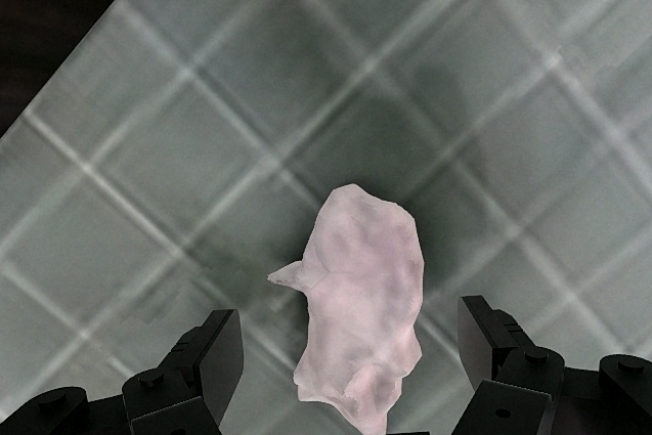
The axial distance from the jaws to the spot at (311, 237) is 0.007 metres.
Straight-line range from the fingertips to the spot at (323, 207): 0.040 metres.
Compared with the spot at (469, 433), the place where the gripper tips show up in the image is higher.
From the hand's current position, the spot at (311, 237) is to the left.
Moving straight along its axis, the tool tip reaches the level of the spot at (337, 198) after 0.006 metres.
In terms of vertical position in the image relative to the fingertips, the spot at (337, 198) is further up.
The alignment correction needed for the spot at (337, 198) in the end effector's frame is 0.004 metres to the left and 0.042 metres up.
